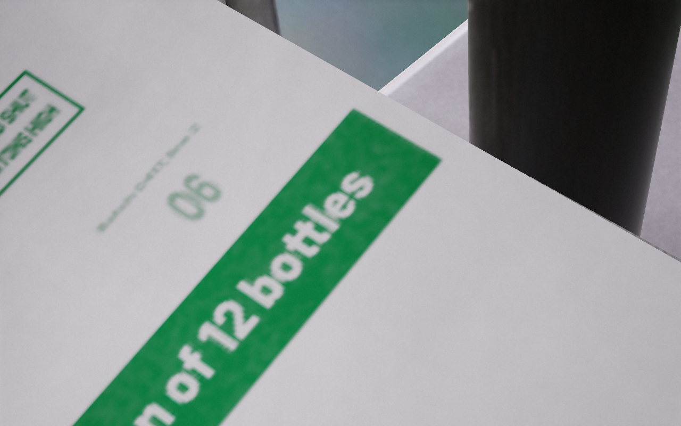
Is it the spot at (18, 110) or the spot at (572, 142) that's closer to the camera?
The spot at (18, 110)

How far is the spot at (636, 423) from where the picture was taken?
0.371 m

Depth to the spot at (614, 207), please.
0.925 m

Okay, the spot at (18, 221) versus the spot at (524, 32): which one's closer to the camera?
The spot at (18, 221)

